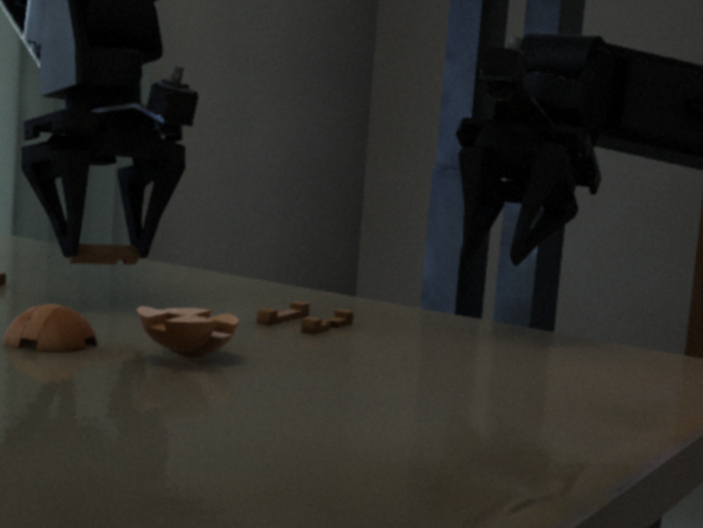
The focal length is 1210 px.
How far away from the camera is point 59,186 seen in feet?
9.012

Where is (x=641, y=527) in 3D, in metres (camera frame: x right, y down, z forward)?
(0.142, 0.128, 0.589)

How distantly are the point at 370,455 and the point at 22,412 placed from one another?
0.179m

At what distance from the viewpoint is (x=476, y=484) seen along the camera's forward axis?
551 millimetres

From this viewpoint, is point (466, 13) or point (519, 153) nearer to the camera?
point (519, 153)

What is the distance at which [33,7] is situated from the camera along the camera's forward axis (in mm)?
927

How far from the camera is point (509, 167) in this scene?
946 millimetres

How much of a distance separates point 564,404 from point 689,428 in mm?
73

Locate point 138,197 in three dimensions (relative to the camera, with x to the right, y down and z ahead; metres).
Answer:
(-0.166, -0.051, 0.939)

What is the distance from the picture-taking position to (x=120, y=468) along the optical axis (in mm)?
535

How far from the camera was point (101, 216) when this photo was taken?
9.325 feet

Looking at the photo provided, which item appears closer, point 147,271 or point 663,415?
point 663,415

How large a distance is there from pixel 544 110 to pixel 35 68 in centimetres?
193.4

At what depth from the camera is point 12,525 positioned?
1.503ft

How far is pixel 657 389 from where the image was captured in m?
0.771

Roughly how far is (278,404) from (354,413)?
0.042 meters

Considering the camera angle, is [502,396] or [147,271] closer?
[502,396]
